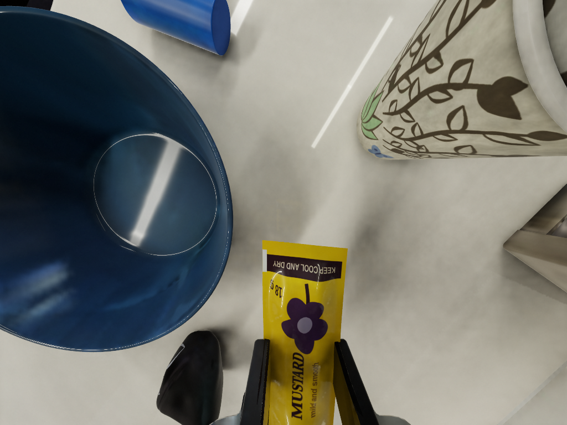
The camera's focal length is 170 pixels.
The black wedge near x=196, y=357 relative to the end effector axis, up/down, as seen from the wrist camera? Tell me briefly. Estimate: 64mm down.
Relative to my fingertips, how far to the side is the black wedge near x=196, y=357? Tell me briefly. Should be 82mm left.
